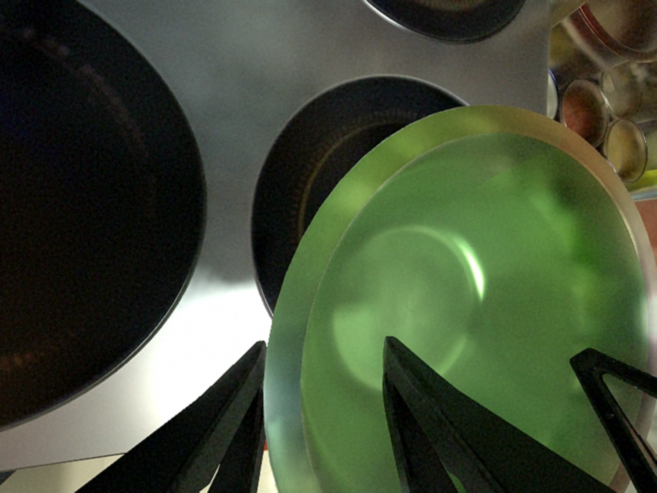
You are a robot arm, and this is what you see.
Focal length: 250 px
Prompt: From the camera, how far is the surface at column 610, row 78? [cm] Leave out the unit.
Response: 48.9

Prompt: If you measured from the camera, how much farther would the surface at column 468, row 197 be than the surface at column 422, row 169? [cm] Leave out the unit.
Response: 3.6

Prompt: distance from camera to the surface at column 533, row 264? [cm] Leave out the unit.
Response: 17.1

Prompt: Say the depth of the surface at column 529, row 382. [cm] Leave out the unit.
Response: 16.8

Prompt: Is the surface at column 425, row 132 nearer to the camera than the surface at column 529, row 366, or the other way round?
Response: surface at column 425, row 132

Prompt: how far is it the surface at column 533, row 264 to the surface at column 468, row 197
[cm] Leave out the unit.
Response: 6.8

